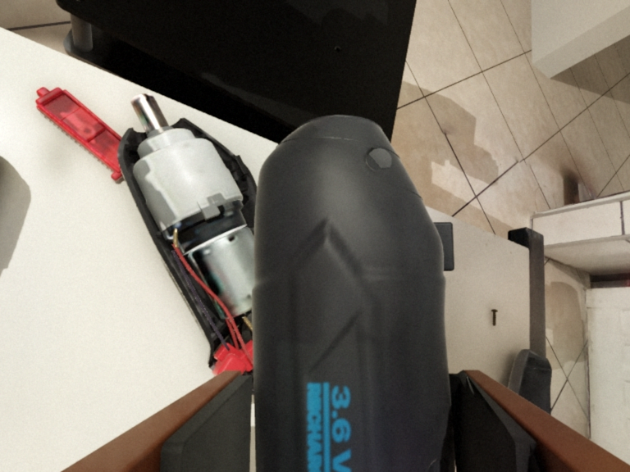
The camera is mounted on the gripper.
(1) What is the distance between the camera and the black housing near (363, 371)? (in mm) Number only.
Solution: 67
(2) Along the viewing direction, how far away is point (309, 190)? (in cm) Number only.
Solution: 7.4
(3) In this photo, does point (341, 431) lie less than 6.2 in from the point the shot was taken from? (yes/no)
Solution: Yes
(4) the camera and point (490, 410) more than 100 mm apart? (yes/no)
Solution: No
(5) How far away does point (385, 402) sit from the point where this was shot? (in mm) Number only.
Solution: 68
